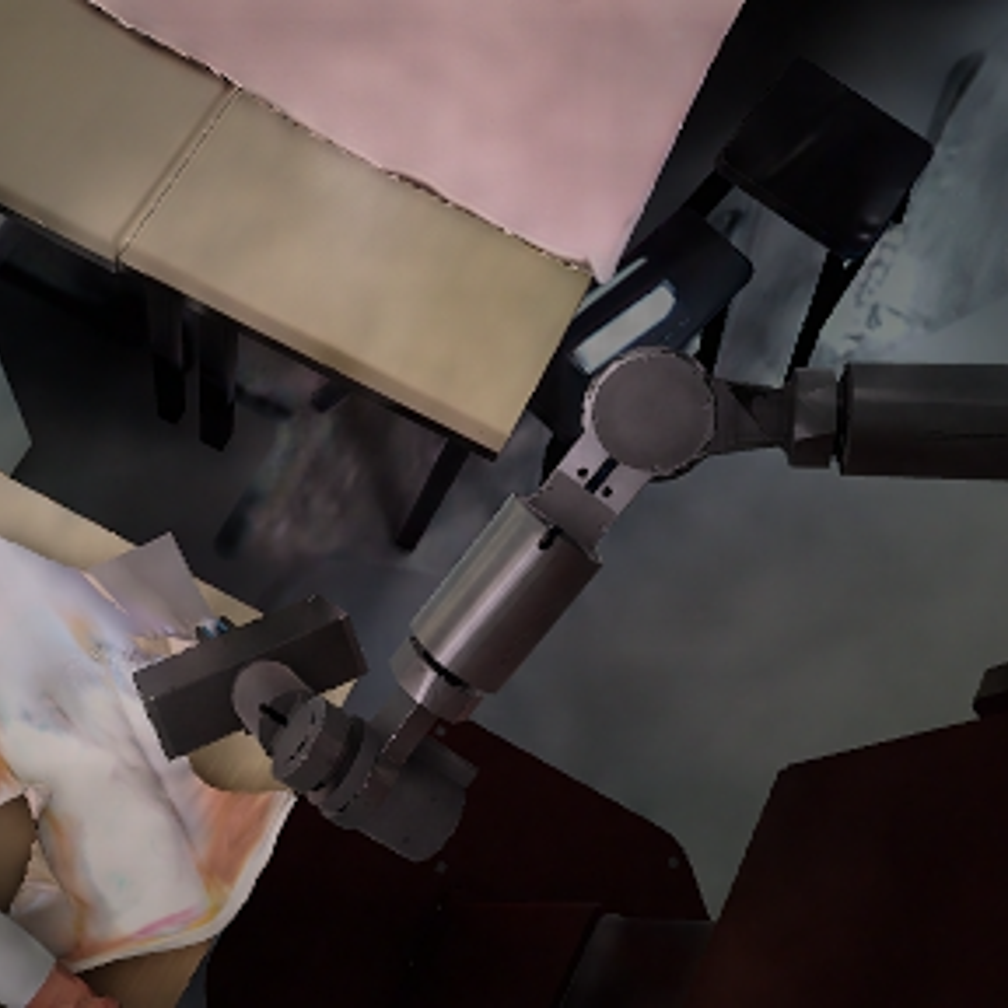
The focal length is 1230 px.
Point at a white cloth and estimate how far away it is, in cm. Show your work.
Position in the image: (141, 855)
Edge pixels: (4, 539), (184, 944)
Size in the image = √((184 - 4)² + (944 - 539)²) = 443 px
Physical size ≈ 35.5 cm
Distance from the camera = focal length × physical size / size in the image = 1230 × 35.5 / 443 = 98.6 cm
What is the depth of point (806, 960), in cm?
51.9
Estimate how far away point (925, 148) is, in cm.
170.1
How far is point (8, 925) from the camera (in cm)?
89.8
